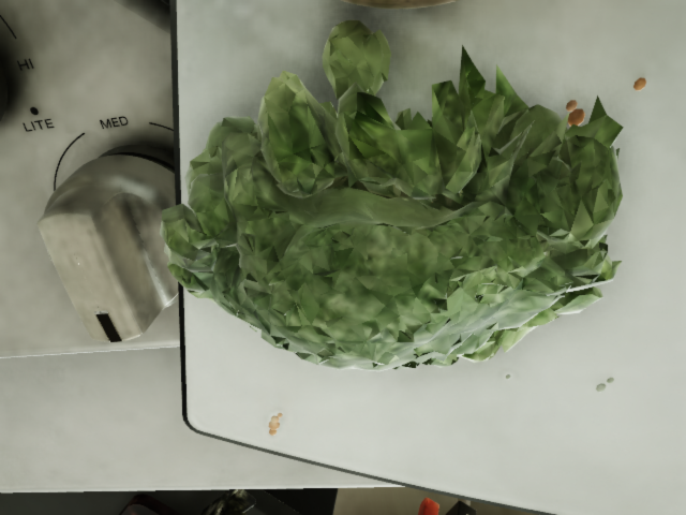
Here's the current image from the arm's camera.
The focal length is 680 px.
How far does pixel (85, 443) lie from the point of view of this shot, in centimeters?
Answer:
About 26.0 centimeters from the camera.
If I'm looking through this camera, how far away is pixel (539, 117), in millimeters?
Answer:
109 millimeters, roughly.
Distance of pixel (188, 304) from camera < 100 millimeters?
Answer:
no
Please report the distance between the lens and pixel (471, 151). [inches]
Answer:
Around 3.5 inches.
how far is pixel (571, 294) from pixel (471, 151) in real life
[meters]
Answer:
I'd say 0.033 meters.
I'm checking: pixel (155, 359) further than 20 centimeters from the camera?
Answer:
yes
